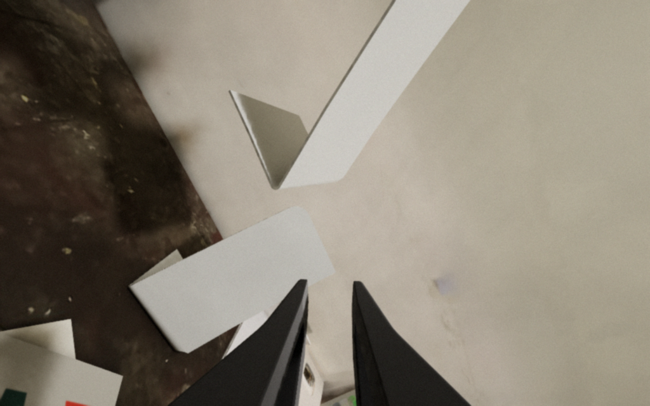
the spot at 2,150 to the white bent stand @ 196,286 straight line - 205 mm
distance from camera to the white bent stand @ 196,286 - 327 mm
true distance the spot at 196,377 to the spot at 33,404 - 180 mm
the spot at 33,404 observed depth - 197 mm
